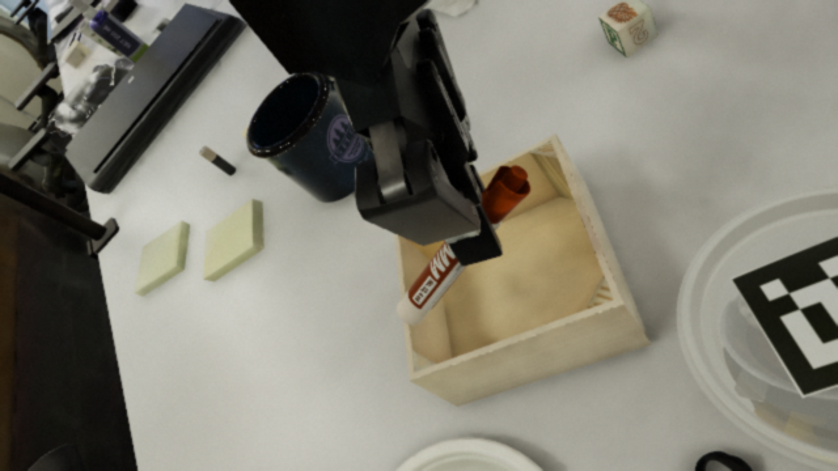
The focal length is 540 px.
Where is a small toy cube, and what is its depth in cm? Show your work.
Position in the image: (627, 29)
Edge pixels: (607, 40), (651, 9)
Span in the image = sqrt((651 - 607)^2 + (40 - 9)^2) = 54 px
Actual span ≈ 4.2 cm
Distance = focal length * actual span / span in the image = 540 * 4.2 / 54 = 42.0 cm
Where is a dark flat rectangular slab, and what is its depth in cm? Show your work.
Position in the image: (111, 136)
Edge pixels: (81, 179), (217, 11)
Span in the image = sqrt((217 - 81)^2 + (179 - 11)^2) = 216 px
Actual span ≈ 38.4 cm
Distance = focal length * actual span / span in the image = 540 * 38.4 / 216 = 96.0 cm
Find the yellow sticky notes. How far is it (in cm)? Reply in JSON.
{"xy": [163, 262], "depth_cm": 67.5}
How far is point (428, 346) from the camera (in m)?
0.360
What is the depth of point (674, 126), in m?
0.386
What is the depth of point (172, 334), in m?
0.606
